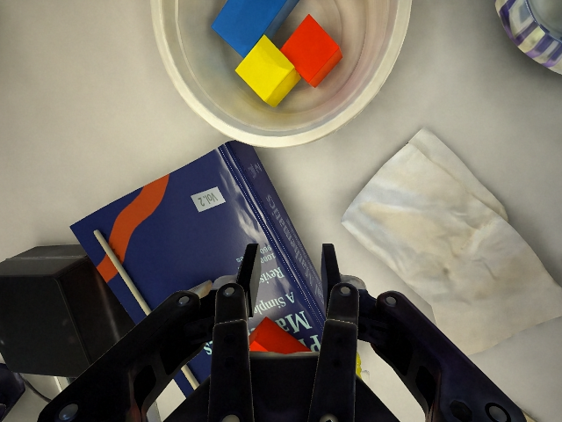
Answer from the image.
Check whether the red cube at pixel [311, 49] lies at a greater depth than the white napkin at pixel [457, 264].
nope

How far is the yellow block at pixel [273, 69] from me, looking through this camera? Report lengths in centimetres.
Roughly 19.5 cm from the viewpoint.

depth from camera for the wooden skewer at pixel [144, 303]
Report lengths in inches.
11.0 in from the camera.

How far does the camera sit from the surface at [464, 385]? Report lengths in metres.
About 0.084 m.

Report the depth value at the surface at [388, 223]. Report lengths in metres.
It's roughly 0.234 m from the lens.

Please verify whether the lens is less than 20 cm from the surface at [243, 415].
yep

